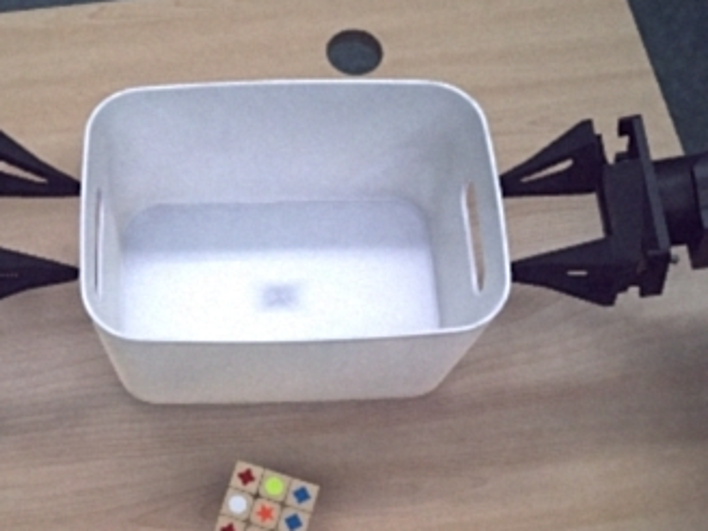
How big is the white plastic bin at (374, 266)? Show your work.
Physical size ≈ 27.1 cm
Opposite edges: (80, 246), (504, 235)
Apparent size = √((504 − 80)² + (246 − 235)²) = 424 px
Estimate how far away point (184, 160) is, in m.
0.703
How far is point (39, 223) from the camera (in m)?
0.756
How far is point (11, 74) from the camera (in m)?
0.810
